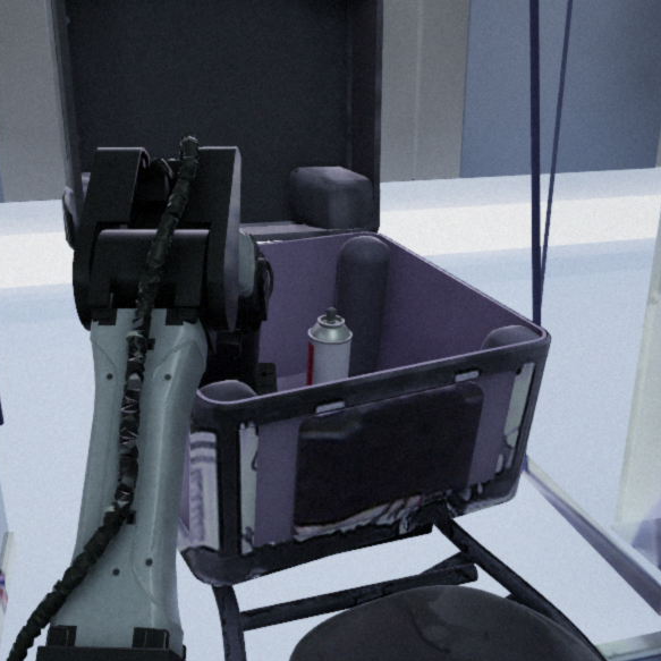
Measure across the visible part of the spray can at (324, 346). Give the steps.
Real span: about 4.9 cm
Edges: (308, 346), (350, 348)
Apparent span = sqrt((350 - 308)^2 + (348 - 346)^2) = 42 px
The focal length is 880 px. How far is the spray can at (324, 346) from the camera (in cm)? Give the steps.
Depth = focal length * real span / apparent span = 880 * 4.9 / 42 = 102.7 cm
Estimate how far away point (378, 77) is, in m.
1.098
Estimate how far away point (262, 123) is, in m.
1.122
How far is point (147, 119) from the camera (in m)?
1.059
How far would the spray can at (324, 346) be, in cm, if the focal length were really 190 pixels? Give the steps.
Depth = focal length * real span / apparent span = 190 * 4.9 / 42 = 22.2 cm
